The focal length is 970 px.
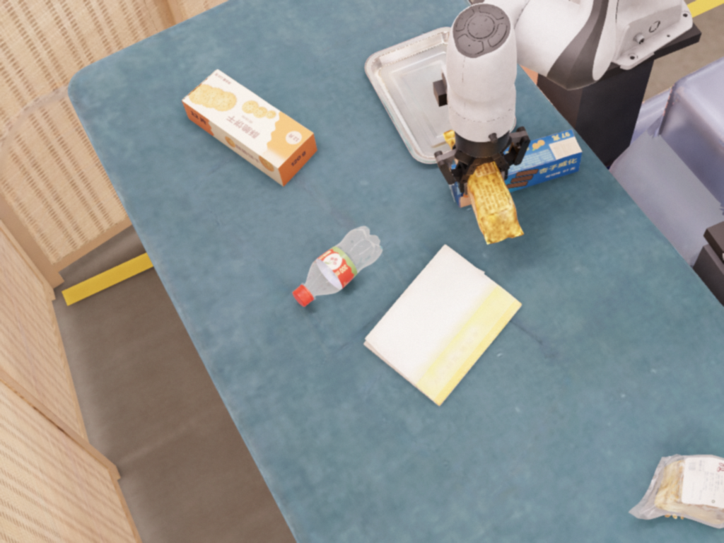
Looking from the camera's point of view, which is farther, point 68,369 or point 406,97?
point 68,369

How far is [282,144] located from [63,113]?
66.6 centimetres

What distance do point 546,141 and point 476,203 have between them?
21.0 cm

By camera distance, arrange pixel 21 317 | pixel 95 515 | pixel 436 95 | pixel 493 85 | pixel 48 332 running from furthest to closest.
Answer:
pixel 48 332
pixel 21 317
pixel 95 515
pixel 436 95
pixel 493 85

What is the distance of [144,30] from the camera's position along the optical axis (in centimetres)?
197.8

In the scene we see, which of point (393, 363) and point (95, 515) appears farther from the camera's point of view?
point (95, 515)

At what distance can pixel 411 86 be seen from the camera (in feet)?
5.46

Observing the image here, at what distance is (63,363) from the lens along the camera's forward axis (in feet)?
7.23

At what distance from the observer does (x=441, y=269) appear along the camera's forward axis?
1.47m

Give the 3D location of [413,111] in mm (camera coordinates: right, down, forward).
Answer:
(86, -270, 1638)

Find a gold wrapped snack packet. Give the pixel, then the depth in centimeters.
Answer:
[500, 226], 139.4 centimeters

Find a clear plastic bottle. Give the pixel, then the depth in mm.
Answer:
[319, 279], 1442 mm

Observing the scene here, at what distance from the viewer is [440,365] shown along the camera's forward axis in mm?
1410

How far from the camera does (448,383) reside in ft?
4.59

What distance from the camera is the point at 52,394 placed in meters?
2.00

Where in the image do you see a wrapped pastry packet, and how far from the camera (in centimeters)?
(681, 488), 125.7 centimeters

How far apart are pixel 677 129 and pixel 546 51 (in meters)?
0.54

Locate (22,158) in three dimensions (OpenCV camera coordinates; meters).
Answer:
(-0.706, -0.236, 2.019)

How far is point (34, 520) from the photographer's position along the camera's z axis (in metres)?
1.40

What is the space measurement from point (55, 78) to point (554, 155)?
1.01 metres
